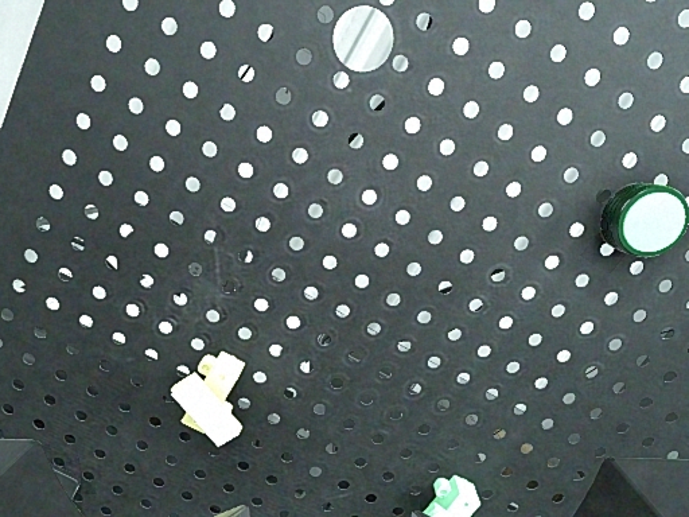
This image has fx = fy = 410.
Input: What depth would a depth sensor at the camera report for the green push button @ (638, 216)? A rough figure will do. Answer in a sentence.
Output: The green push button @ (638, 216) is at a depth of 6 inches.
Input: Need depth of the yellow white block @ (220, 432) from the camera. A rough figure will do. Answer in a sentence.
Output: The image puts the yellow white block @ (220, 432) at a depth of 7 inches.
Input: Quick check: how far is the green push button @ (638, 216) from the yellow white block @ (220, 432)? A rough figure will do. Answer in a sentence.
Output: The real-world distance between the green push button @ (638, 216) and the yellow white block @ (220, 432) is approximately 7 inches.
